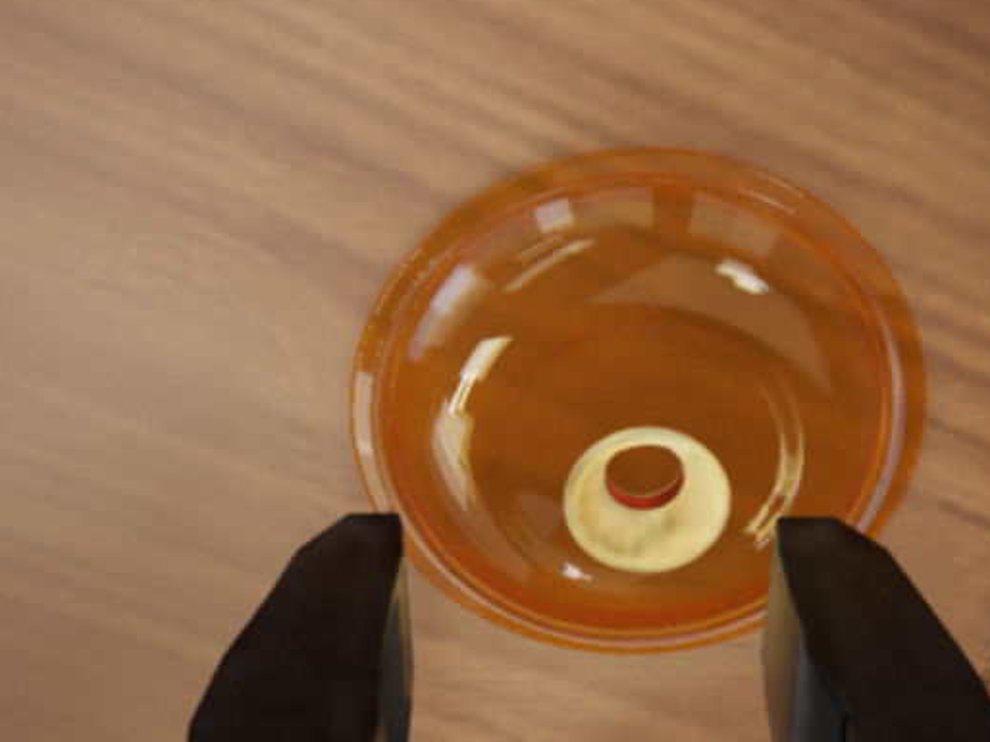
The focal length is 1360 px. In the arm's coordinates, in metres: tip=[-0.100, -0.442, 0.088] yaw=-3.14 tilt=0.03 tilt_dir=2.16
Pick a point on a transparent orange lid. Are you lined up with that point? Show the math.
Transparent orange lid: pixel (555, 502)
Spot straight below the gripper: (589, 465)
Offset right in the picture: about -0.005 m
Offset up in the picture: about -0.014 m
Picture right, in the arm's axes = (cos(yaw), sin(yaw)) = (cos(-3.14), sin(-3.14)) = (-1.000, -0.002)
Picture up, in the arm's axes = (-sin(yaw), cos(yaw)) = (0.002, -1.000)
Move = offset right * picture right + offset up * picture up = -0.005 * (-1.000, -0.002) + (-0.014) * (0.002, -1.000) = (0.005, 0.014) m
Target = tip + move = (-0.100, -0.442) + (0.005, 0.014) = (-0.095, -0.428) m
Length of the move = sqrt(0.005^2 + 0.014^2) = 0.015 m
Lined up (within 0.02 m)? 0.015 < 0.02, so yes
